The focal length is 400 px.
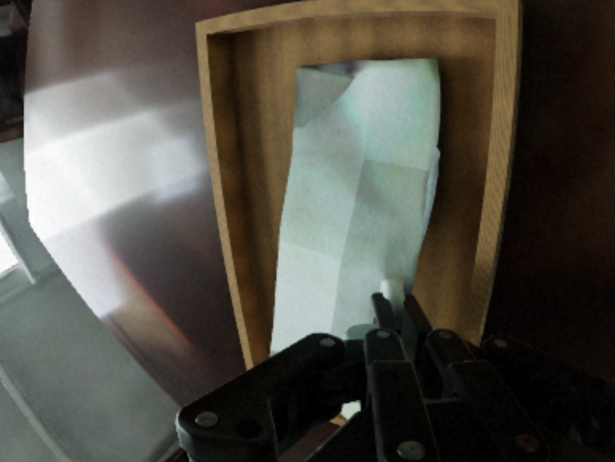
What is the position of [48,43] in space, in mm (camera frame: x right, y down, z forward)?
(-280, -207, 339)

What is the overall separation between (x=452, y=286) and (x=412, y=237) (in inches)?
1.77

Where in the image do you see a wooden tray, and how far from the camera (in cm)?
(390, 3), 13.9 cm

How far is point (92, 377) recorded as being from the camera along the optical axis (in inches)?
36.98

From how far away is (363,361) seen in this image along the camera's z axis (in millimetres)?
118

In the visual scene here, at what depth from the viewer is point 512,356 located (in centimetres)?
10.8

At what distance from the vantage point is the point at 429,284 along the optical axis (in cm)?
19.6

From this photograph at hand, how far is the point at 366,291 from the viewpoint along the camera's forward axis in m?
0.170

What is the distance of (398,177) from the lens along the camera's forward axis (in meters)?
0.168

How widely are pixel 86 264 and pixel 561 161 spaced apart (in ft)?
1.682

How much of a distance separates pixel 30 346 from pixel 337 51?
44.99 inches

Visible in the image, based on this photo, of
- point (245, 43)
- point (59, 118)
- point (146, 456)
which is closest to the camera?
point (245, 43)

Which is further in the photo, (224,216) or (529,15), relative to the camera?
(224,216)

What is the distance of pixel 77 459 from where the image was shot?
75.8 centimetres

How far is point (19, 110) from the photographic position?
1.075 m

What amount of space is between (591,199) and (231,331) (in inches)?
11.12

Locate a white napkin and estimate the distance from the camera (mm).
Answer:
(367,108), 166 mm

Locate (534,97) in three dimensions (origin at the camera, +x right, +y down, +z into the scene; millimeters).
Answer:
(93, -58, 143)
